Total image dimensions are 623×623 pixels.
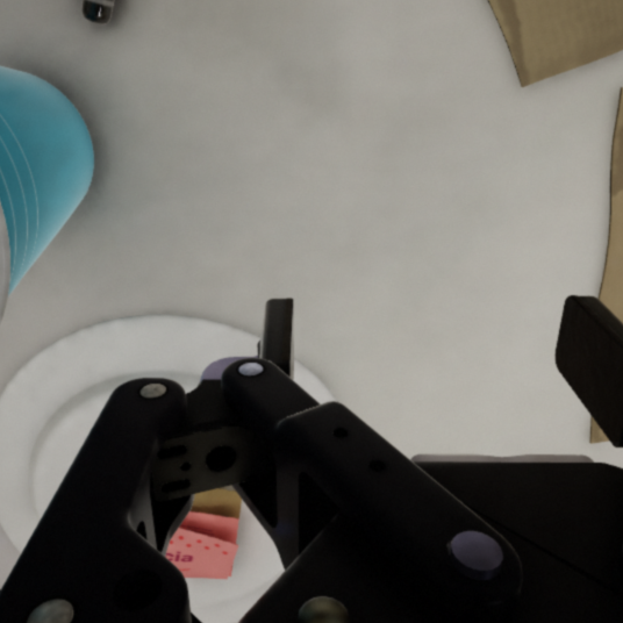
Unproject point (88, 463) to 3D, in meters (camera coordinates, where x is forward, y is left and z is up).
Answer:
(0.095, 0.035, -0.024)

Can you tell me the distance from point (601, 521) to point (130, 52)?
8.51 inches

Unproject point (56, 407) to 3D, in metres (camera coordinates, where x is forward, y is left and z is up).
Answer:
(0.277, 0.118, -0.044)

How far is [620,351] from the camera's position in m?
0.134

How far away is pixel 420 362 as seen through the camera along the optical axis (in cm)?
27.8

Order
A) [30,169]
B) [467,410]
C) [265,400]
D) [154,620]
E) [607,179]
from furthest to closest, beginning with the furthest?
[467,410] > [607,179] > [30,169] > [265,400] > [154,620]

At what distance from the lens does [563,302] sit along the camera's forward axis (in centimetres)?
26.7

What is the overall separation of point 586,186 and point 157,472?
0.210 metres

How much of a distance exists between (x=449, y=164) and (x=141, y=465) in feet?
0.615

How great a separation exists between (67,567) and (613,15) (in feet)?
0.798

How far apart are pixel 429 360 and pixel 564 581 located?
0.201 meters

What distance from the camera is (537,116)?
0.771 feet

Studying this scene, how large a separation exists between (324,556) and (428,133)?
19.2cm

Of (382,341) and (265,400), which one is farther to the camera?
(382,341)

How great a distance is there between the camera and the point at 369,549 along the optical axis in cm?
8.3

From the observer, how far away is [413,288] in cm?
26.3

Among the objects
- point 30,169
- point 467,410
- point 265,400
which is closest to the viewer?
point 265,400

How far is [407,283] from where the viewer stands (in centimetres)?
26.2

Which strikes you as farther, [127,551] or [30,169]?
[30,169]

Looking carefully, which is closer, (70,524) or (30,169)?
(70,524)

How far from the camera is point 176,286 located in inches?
10.28

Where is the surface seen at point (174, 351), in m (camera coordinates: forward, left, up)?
(0.268, 0.061, -0.018)

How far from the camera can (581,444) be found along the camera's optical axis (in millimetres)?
297
